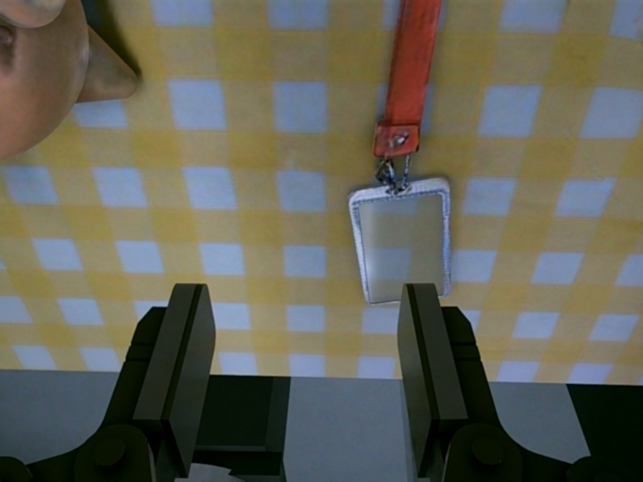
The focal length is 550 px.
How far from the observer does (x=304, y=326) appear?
1.306ft

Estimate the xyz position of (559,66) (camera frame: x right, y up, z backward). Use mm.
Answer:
(115, 84, -266)

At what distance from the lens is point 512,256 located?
13.65 inches

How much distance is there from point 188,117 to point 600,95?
0.211 meters

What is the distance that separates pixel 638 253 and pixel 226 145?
0.848ft

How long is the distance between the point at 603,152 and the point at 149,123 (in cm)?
24.5

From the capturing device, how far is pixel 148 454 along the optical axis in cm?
9.3

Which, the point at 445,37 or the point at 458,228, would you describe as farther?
the point at 458,228

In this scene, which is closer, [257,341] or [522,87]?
[522,87]

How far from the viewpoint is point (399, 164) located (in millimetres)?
305

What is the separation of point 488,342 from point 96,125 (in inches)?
11.76

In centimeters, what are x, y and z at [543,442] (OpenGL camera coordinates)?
(74.1, -67.2, -183.5)

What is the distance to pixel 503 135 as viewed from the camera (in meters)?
0.291

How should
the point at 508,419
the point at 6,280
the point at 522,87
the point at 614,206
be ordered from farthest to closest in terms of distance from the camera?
the point at 508,419 > the point at 6,280 > the point at 614,206 > the point at 522,87

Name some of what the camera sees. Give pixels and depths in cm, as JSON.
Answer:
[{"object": "red lanyard", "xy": [397, 233], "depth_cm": 33.6}]

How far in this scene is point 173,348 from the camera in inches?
4.37

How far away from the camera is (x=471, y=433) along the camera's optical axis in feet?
0.313

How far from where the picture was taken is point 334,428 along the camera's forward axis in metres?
1.832
